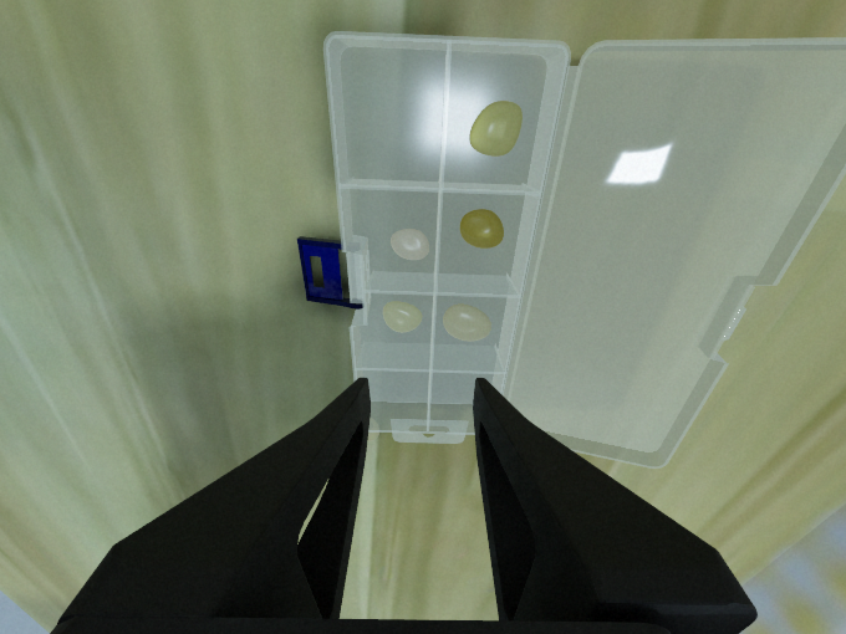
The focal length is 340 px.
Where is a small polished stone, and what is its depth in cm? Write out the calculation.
Pixel: (477, 229)
Opposite edges: (460, 228), (503, 228)
Size in pixels = 503 − 460 = 43 px
Physical size ≈ 1.5 cm
Distance = focal length × physical size ÷ size in pixels = 340 × 1.5 ÷ 43 = 11.9 cm
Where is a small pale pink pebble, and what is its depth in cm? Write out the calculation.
Pixel: (413, 240)
Opposite edges: (390, 244), (428, 244)
Size in pixels = 428 − 390 = 38 px
Physical size ≈ 1.4 cm
Distance = focal length × physical size ÷ size in pixels = 340 × 1.4 ÷ 38 = 12.5 cm
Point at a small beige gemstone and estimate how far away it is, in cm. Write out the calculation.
Pixel: (454, 320)
Opposite edges: (444, 315), (490, 330)
Size in pixels = √((490 − 444)² + (330 − 315)²) = 48 px
Physical size ≈ 2.0 cm
Distance = focal length × physical size ÷ size in pixels = 340 × 2.0 ÷ 48 = 14.2 cm
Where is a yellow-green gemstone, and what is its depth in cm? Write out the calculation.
Pixel: (497, 119)
Opposite edges: (475, 120), (518, 135)
Size in pixels = √((518 − 475)² + (135 − 120)²) = 46 px
Physical size ≈ 1.4 cm
Distance = focal length × physical size ÷ size in pixels = 340 × 1.4 ÷ 46 = 10.3 cm
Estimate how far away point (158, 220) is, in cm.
12.7
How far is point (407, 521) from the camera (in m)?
0.229
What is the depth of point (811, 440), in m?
0.187
